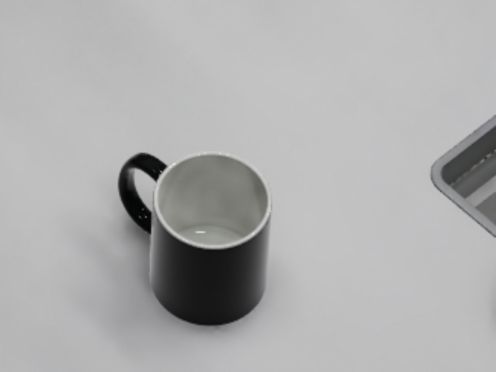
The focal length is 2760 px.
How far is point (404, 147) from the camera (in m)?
2.021
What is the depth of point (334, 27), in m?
2.095
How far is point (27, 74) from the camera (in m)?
2.081
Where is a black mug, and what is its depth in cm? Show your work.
Pixel: (206, 220)
Edges: (195, 153), (195, 323)
Size in pixels = 323 − 153 = 170 px
True size ≈ 12.1 cm
Distance = focal length × true size / size in pixels = 2760 × 12.1 / 170 = 196.4 cm
